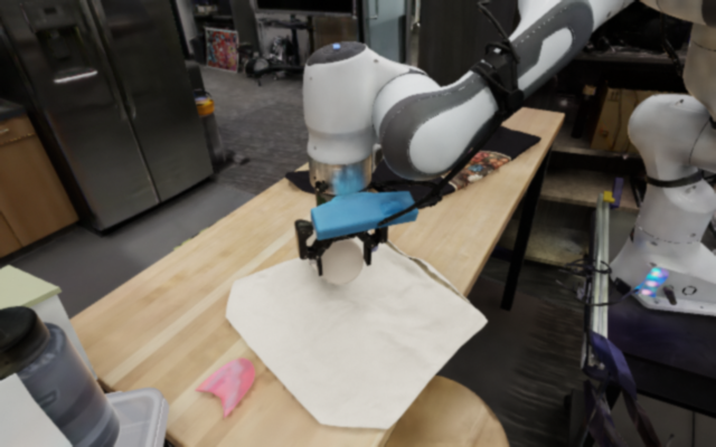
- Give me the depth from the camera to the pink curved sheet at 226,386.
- 0.62 metres
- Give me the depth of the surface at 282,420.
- 0.58 metres
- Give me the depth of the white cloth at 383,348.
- 0.67 metres
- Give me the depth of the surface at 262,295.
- 0.77 metres
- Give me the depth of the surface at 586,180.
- 2.12 metres
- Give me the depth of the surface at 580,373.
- 1.72 metres
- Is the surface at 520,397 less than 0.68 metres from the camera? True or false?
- false
